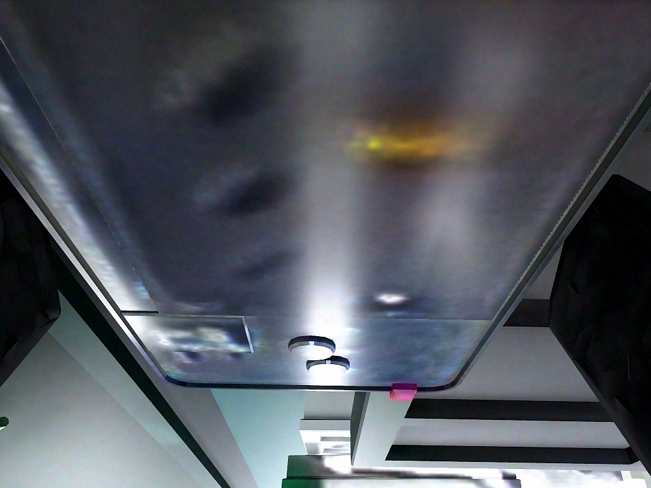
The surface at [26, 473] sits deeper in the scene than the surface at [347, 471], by 0.903 m.
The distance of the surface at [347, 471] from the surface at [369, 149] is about 0.668 m.
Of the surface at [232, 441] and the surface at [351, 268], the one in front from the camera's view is the surface at [351, 268].
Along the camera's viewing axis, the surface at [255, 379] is 0.137 m out.
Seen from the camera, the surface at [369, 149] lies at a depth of 0.063 m.
